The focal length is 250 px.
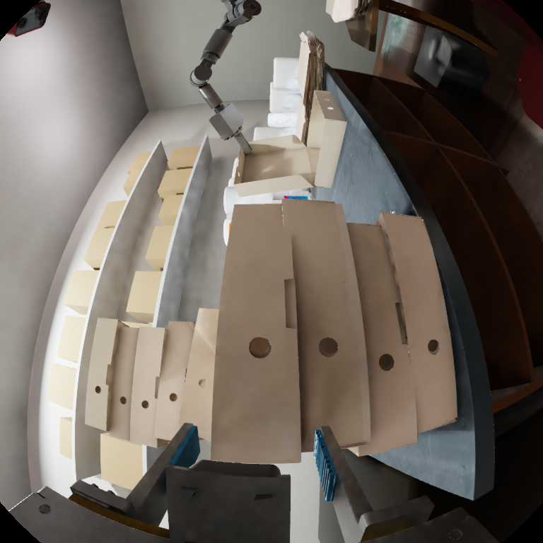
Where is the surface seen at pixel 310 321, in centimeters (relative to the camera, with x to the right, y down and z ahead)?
(3.1, 4.1, 19.6)

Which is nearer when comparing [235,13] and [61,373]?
[235,13]

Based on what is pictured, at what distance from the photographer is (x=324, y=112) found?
55.1 cm

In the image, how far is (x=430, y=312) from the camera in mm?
215

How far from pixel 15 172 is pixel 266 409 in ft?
6.20

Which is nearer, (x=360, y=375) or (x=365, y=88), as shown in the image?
(x=360, y=375)

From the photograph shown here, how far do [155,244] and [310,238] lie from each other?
118.5 cm

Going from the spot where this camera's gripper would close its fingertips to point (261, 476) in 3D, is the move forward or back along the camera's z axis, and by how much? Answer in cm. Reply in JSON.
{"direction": "back", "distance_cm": 8.7}

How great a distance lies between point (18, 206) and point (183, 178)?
3.921ft

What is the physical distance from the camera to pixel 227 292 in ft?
0.64

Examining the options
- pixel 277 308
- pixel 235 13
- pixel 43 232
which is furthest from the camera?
pixel 43 232

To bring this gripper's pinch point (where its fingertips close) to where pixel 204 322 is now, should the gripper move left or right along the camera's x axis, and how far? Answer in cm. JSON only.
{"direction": "left", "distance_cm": 12.0}

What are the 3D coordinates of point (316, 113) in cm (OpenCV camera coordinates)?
(15.4, -54.2, 71.2)

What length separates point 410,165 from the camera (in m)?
0.85

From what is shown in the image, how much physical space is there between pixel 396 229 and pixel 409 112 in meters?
1.10

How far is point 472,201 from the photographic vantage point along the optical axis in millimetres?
597

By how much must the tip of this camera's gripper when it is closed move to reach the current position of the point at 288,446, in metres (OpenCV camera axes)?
(0.020, 0.008, 0.006)

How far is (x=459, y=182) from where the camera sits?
0.65 metres

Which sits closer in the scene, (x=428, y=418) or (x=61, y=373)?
(x=428, y=418)

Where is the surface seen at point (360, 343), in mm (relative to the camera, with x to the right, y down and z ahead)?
(74, 59, 187)

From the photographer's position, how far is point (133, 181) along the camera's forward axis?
146.9 centimetres

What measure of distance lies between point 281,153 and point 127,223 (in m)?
1.05

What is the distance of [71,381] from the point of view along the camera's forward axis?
82.8 centimetres

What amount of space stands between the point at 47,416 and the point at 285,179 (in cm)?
185.1

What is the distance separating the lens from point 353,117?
1.557 ft

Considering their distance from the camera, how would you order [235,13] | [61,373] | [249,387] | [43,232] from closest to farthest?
[249,387]
[235,13]
[61,373]
[43,232]

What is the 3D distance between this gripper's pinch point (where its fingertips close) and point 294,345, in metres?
0.07
